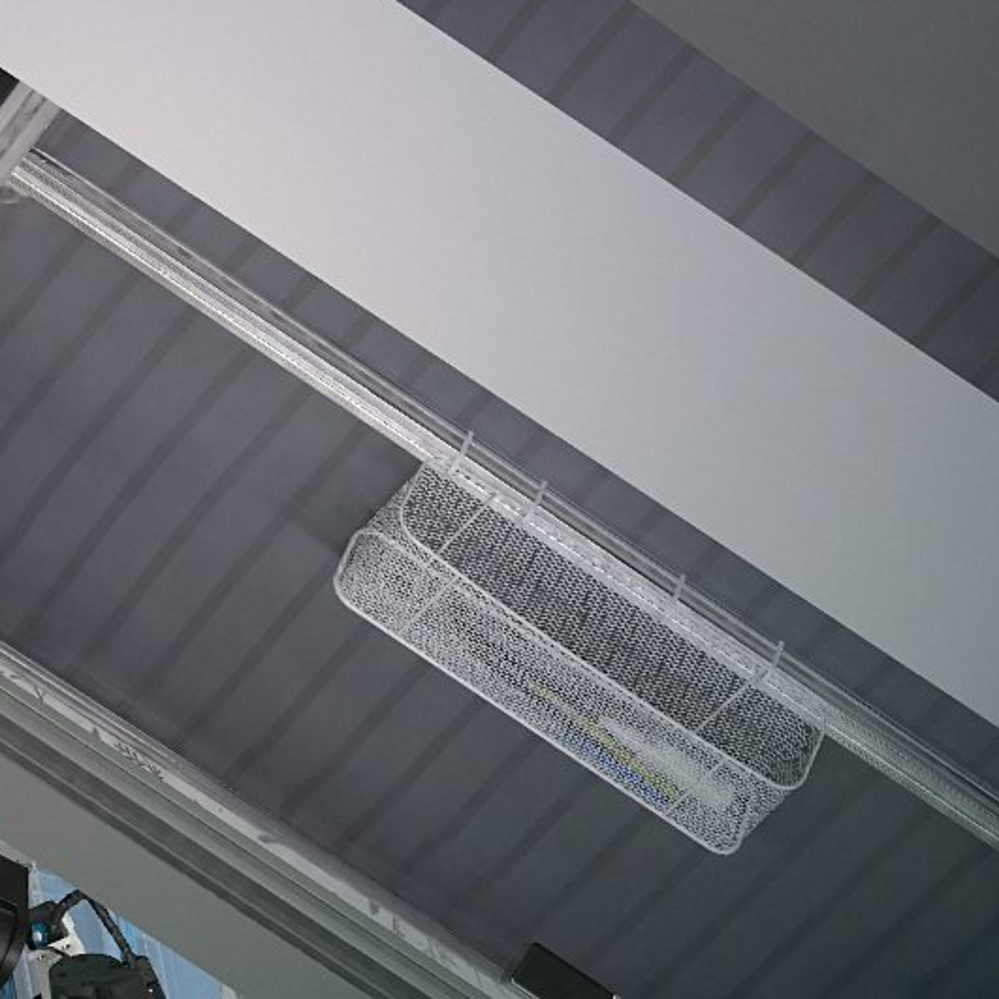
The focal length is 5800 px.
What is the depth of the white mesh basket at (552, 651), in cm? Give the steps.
Real size ≈ 15.0 cm
Edge pixels: (530, 729), (633, 576)
Apparent size = √((633 − 530)² + (729 − 576)²) = 184 px
Distance = focal length × real size / apparent size = 5800 × 15.0 / 184 = 472.8 cm
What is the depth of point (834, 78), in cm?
572.1
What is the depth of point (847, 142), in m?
5.762
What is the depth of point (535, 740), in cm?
488.1
